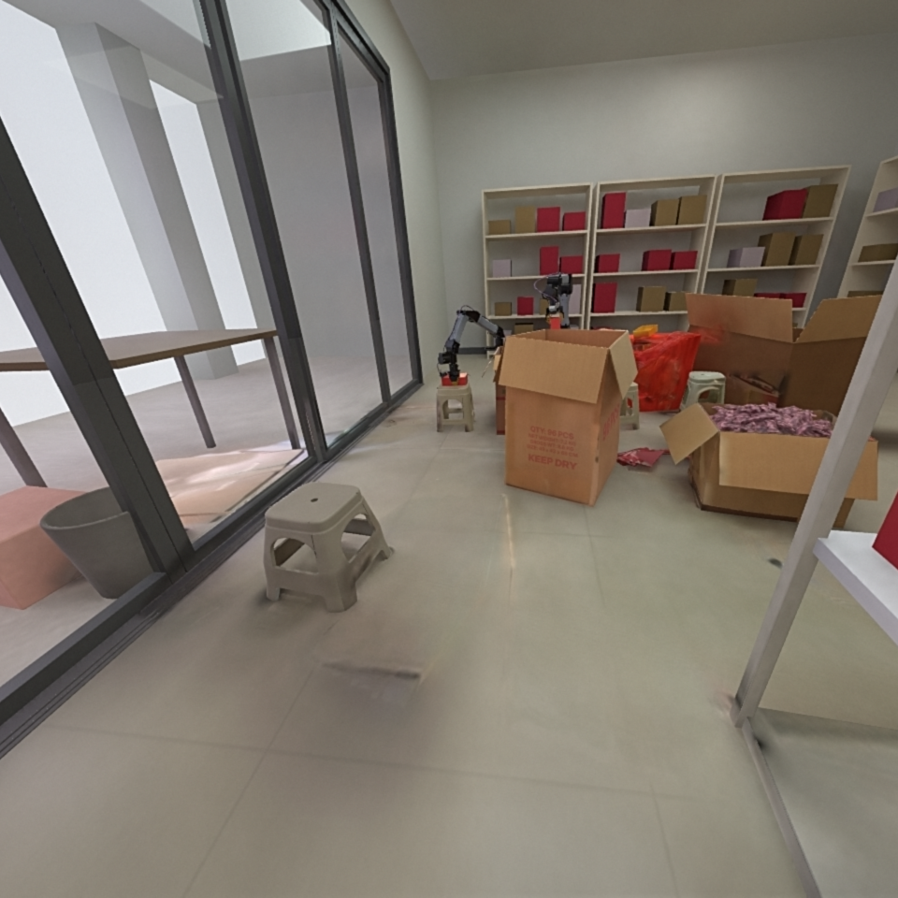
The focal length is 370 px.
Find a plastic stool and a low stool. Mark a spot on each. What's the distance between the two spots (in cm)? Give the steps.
Plastic stool: at (318, 512), depth: about 111.1 cm
Low stool: at (461, 395), depth: about 241.8 cm
Difference in the image plane: about 64.1 cm
Depth difference = 241.8 - 111.1 = 130.7 cm
Distance = sqrt(difference in the image plane^2 + depth difference^2) = sqrt(64.1^2 + 130.7^2) = 145.6 cm
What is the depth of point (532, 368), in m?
1.49
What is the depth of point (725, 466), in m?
1.38
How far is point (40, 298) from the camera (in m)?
0.91
